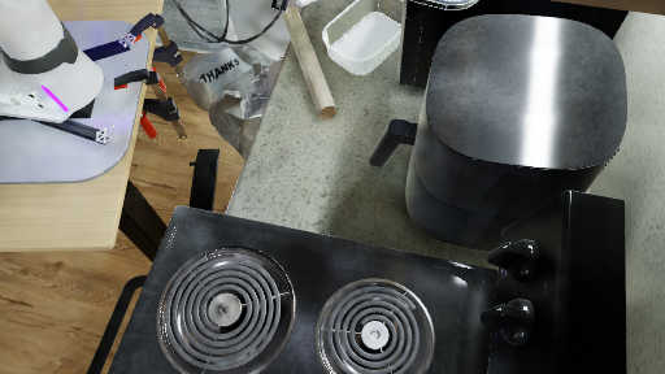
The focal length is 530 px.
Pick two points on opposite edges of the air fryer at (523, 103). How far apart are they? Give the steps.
Real span ≈ 38.3 cm
Edge pixels: (439, 241), (575, 20)
Span in the image = √((575 − 439)² + (241 − 20)²) = 259 px
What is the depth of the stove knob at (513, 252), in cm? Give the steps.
Real span ≈ 4.3 cm
Edge pixels: (501, 245), (535, 267)
Span in the image = √((535 − 501)² + (267 − 245)²) = 40 px
Depth = focal length × real span / span in the image = 530 × 4.3 / 40 = 57.0 cm
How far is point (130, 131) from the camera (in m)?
1.084
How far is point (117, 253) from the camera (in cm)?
188.1
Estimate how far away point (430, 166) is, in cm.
74.5
